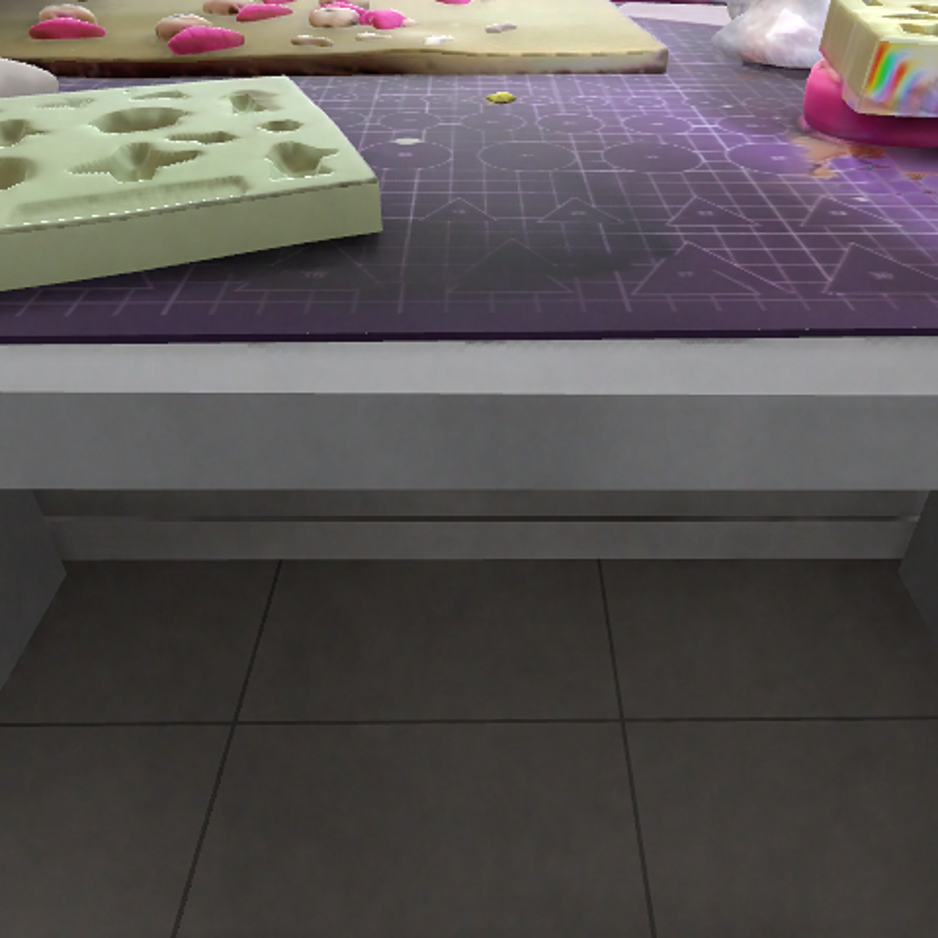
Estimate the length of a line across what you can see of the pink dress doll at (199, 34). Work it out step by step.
Actual size ≈ 3.8 cm
Opposite edges: (156, 34), (241, 34)
Apparent size = 241 - 156 = 85 px
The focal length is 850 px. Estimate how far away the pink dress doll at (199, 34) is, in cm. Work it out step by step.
Distance from the camera = focal length · actual size / apparent size = 850 · 3.8 / 85 = 38.0 cm
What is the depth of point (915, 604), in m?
1.16
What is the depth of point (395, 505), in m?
1.17
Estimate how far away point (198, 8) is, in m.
0.41
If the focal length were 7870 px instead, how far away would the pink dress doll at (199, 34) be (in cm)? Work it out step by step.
Distance from the camera = focal length · actual size / apparent size = 7870 · 3.8 / 85 = 351.8 cm
